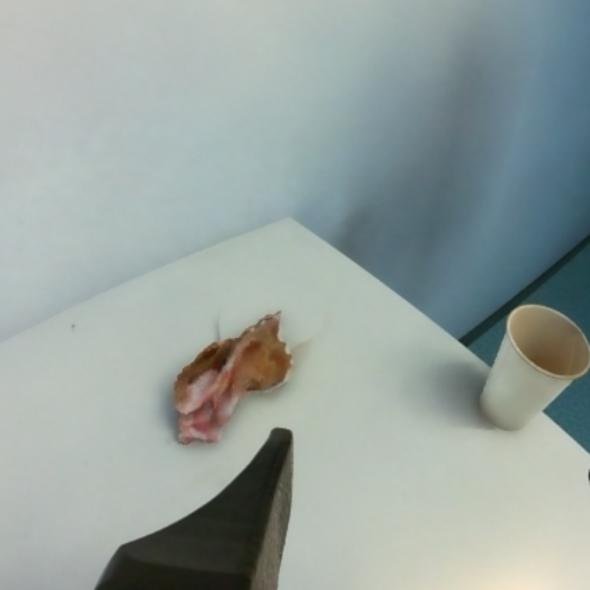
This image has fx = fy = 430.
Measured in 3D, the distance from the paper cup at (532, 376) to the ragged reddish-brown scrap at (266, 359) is 20 centimetres.
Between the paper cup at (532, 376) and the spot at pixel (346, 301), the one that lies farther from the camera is the spot at pixel (346, 301).
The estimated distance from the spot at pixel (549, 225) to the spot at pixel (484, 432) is 132 centimetres.
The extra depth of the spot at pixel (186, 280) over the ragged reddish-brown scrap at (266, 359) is 11 centimetres.
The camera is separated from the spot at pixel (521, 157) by 89 centimetres.
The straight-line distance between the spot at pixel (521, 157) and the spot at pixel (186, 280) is 85 centimetres.
